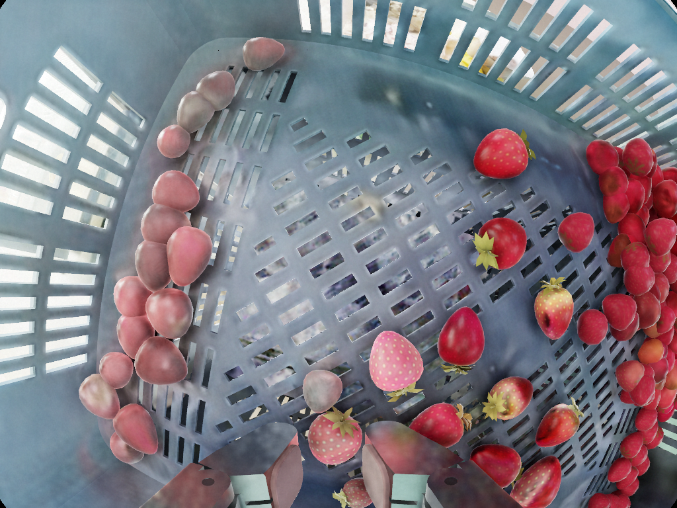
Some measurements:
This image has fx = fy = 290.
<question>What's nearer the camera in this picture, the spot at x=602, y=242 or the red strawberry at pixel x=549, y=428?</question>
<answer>red strawberry at pixel x=549, y=428</answer>
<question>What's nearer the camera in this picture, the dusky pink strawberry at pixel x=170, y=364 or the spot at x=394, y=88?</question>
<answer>dusky pink strawberry at pixel x=170, y=364</answer>
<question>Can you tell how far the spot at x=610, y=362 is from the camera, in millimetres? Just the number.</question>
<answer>157</answer>
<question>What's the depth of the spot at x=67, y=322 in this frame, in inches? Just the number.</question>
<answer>17.4</answer>
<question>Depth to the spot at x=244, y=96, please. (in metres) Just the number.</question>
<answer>0.172</answer>
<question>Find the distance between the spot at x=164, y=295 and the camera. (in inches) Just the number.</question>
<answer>5.6</answer>
